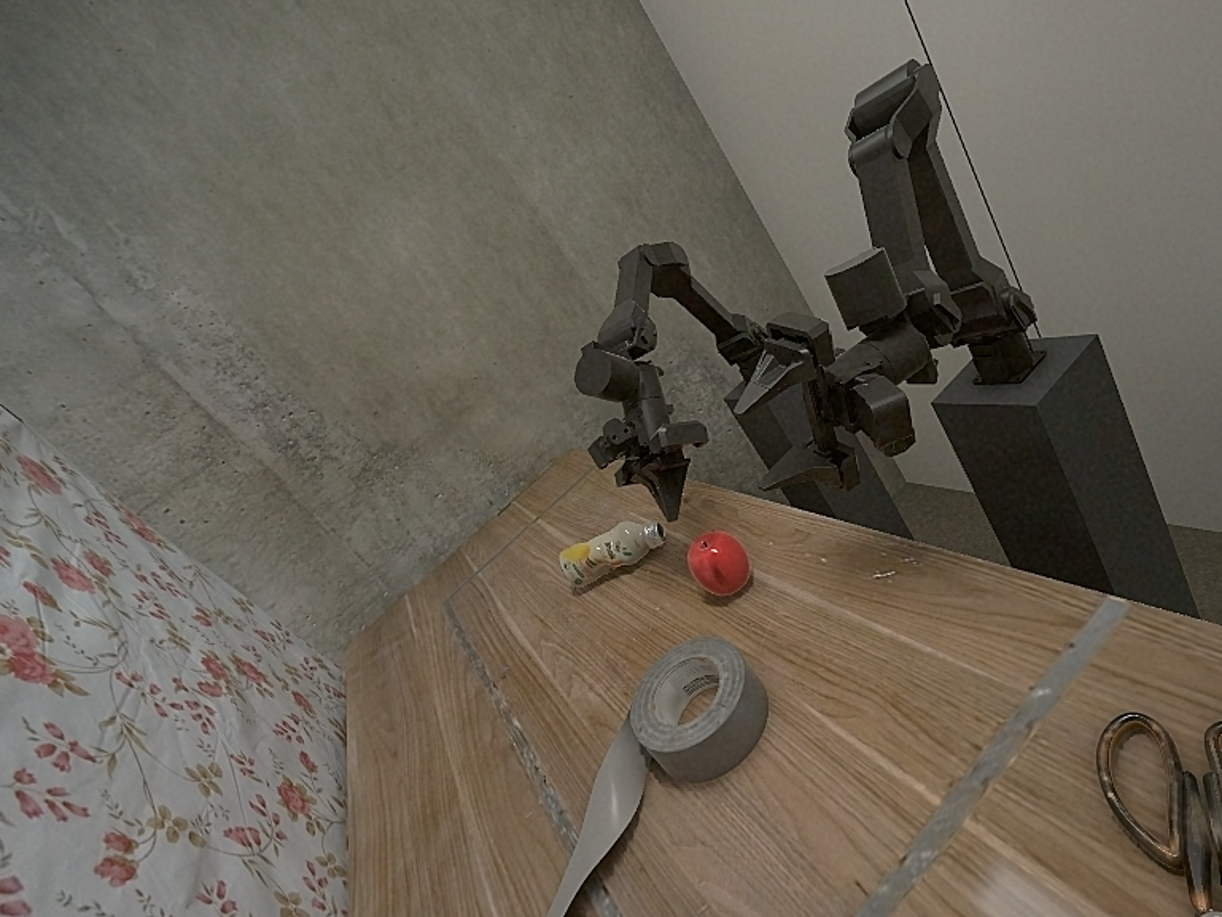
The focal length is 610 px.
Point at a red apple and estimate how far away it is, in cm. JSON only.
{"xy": [723, 573], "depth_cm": 73.5}
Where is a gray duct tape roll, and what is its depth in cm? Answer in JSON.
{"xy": [681, 672], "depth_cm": 65.2}
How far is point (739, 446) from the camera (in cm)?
182.7
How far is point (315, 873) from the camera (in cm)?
74.3
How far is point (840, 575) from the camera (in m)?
0.681
